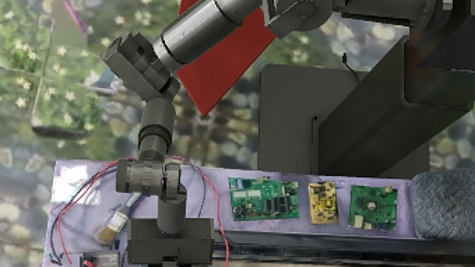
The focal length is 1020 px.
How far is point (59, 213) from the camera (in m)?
2.033
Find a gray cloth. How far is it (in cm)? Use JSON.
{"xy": [447, 199], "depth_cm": 212.0}
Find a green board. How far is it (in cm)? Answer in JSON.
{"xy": [274, 204], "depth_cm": 209.4}
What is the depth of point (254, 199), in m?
2.097
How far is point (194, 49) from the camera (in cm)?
183.0
